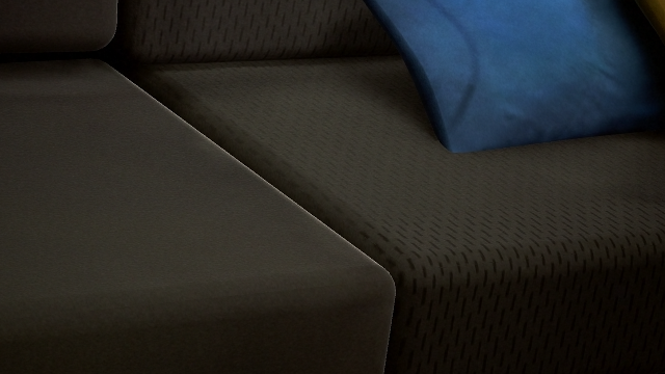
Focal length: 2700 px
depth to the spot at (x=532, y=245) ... 7.8 feet.
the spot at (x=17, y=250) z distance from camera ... 7.3 feet.
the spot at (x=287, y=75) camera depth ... 9.0 feet.
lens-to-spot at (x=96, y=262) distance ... 7.3 feet.
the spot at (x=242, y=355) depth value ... 7.3 feet.
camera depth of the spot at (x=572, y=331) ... 7.9 feet.
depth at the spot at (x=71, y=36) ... 8.6 feet.
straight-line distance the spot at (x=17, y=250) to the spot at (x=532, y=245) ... 1.5 feet.
